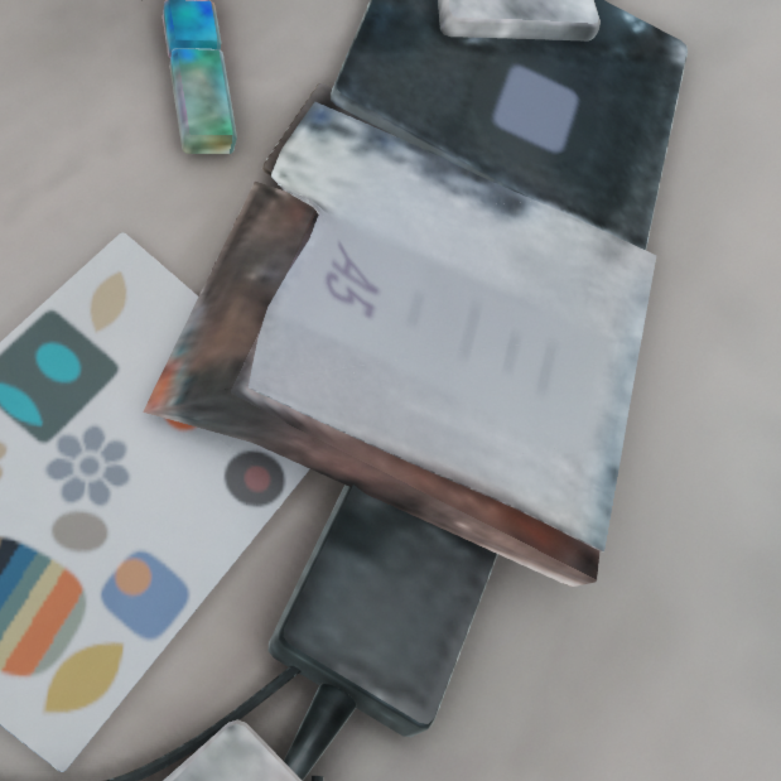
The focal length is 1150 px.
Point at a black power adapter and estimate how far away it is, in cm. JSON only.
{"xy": [403, 586], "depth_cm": 48.7}
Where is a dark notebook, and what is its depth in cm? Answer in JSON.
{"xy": [539, 139], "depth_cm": 60.8}
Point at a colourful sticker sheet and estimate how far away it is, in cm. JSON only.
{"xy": [99, 555], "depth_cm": 48.6}
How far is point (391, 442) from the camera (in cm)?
49.7
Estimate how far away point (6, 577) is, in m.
0.474
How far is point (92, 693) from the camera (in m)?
0.467
